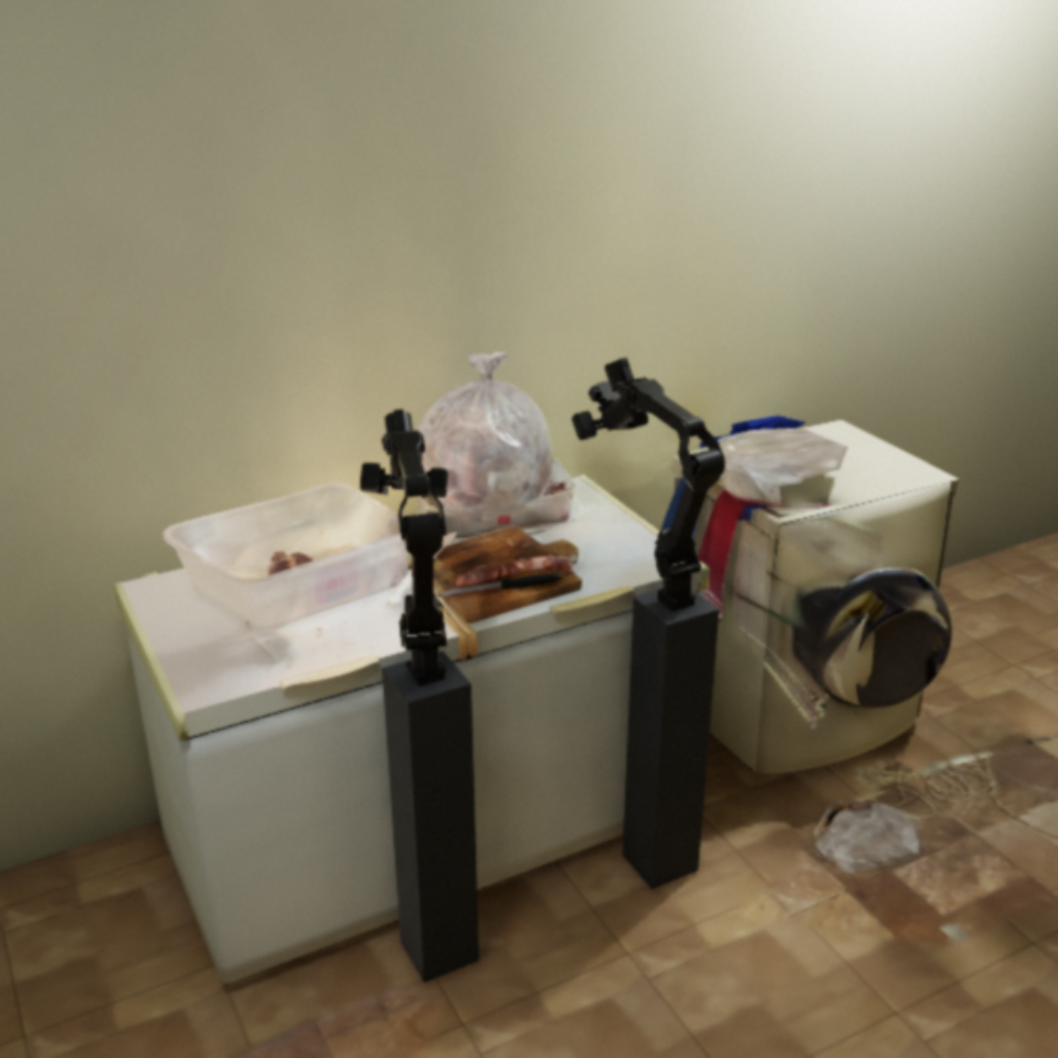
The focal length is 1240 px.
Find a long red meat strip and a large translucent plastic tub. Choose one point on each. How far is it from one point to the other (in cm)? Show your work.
Long red meat strip: at (561, 562), depth ≈ 287.7 cm
Large translucent plastic tub: at (343, 543), depth ≈ 305.4 cm
Offset in the image plane ≈ 53.7 cm
Depth offset = 305.4 - 287.7 = 17.7 cm
Straight-line distance = sqrt(offset in the image plane^2 + depth offset^2) = sqrt(53.7^2 + 17.7^2) = 56.5 cm
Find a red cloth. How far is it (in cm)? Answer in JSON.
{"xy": [713, 546], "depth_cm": 326.4}
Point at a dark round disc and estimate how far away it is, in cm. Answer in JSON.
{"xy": [915, 642], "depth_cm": 331.2}
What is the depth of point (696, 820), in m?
3.060
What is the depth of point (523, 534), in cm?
303.3
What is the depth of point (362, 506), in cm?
297.3
